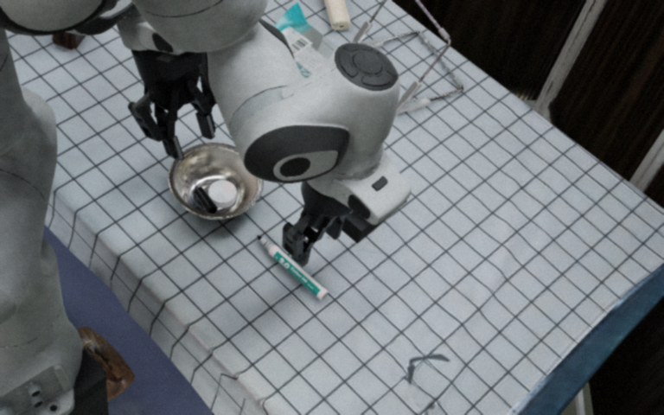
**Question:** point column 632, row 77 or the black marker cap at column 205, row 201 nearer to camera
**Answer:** the black marker cap at column 205, row 201

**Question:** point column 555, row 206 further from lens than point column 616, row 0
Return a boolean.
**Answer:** false

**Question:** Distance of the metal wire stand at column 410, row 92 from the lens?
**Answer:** 1.44 meters

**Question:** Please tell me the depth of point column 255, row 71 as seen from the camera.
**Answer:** 0.92 meters

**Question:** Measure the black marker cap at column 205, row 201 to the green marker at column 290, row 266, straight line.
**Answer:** 0.16 meters

